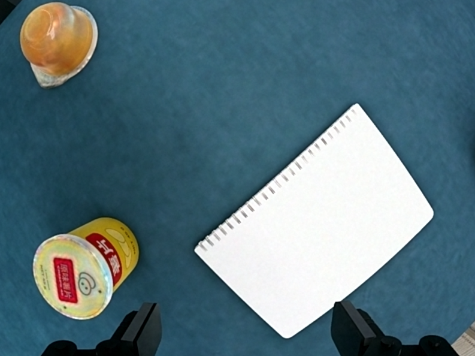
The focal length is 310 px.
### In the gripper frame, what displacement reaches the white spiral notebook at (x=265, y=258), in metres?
Right 0.022 metres, then down 0.019 metres, then forward 0.141 metres

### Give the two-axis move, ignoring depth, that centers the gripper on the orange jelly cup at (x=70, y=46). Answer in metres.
Left 0.166 metres, then up 0.186 metres

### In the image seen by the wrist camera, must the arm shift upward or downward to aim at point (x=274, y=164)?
Up

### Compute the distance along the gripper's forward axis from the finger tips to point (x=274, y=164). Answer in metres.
Around 0.149 metres

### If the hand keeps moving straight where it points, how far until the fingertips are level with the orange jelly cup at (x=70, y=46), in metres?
Around 0.119 metres

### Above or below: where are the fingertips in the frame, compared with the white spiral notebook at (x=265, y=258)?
Below

